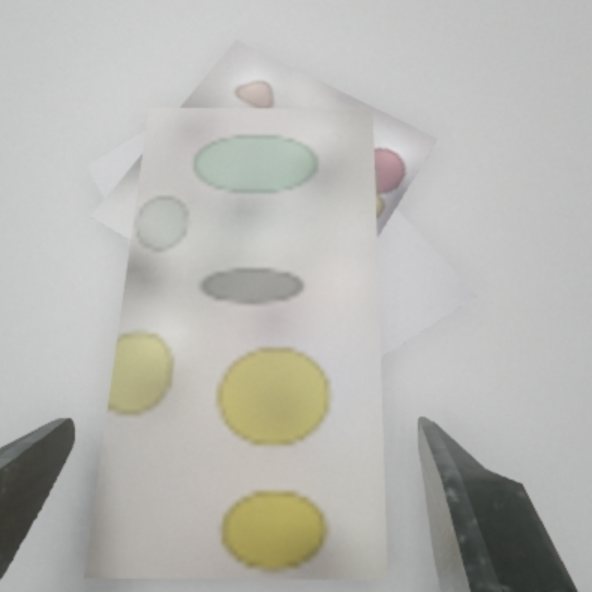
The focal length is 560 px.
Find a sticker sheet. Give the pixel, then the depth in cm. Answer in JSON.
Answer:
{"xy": [215, 469], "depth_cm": 14.4}

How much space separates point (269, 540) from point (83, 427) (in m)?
0.059

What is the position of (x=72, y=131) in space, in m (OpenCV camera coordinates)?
(-0.073, -0.055, 0.185)

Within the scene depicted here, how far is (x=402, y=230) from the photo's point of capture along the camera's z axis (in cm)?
16.6

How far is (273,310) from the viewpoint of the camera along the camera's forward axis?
0.156 meters

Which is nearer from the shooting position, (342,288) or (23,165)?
(342,288)

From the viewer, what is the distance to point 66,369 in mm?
160

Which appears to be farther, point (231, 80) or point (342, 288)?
point (231, 80)

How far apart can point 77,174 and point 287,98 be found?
72 millimetres

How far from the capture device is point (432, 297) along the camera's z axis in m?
0.159

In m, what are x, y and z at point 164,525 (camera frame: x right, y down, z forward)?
(-0.032, 0.056, 0.140)

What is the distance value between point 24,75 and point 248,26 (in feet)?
0.259

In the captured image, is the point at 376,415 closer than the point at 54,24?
Yes

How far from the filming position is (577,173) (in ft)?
0.568

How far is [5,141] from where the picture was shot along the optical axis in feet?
0.605

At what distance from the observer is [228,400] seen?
0.149 metres

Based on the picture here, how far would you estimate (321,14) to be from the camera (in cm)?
19.7

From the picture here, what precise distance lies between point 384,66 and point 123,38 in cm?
9.3
